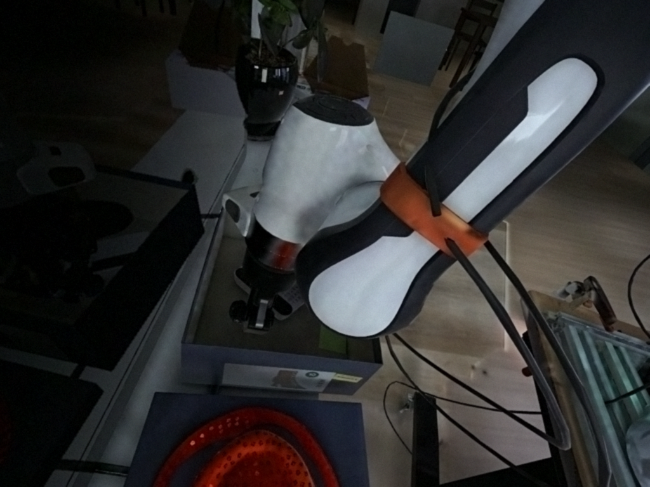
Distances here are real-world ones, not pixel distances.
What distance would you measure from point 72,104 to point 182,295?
408 millimetres

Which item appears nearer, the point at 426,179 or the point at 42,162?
the point at 426,179

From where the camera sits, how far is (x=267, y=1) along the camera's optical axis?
2.467 feet

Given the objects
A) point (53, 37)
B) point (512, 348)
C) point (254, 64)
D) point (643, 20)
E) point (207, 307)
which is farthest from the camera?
point (512, 348)

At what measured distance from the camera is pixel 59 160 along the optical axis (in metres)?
0.223

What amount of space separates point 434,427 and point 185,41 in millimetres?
1110

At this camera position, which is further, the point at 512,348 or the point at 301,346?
the point at 512,348

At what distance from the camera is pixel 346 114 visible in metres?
0.260

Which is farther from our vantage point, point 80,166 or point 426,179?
point 80,166

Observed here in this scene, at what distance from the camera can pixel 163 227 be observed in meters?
0.419

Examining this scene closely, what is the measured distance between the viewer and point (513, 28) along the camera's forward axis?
0.154 metres

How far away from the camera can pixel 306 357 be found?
0.420 m

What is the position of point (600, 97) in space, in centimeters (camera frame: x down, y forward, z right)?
(-6.4, 14.0, 12.0)

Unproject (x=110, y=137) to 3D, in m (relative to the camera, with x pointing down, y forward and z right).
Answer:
(-0.090, 0.273, -0.182)

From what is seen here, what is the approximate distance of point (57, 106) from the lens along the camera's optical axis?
21.2 cm

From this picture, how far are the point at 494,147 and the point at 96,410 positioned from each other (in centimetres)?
43.3

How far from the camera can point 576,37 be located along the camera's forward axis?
134 mm

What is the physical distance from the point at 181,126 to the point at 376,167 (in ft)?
0.916

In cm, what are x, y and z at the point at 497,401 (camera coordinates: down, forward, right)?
(61.2, 124.4, 66.8)

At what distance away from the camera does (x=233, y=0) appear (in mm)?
520

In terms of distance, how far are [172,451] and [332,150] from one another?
373 millimetres

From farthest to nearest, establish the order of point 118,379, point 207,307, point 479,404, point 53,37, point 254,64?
point 479,404, point 254,64, point 207,307, point 118,379, point 53,37

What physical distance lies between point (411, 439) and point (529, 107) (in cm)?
118.8
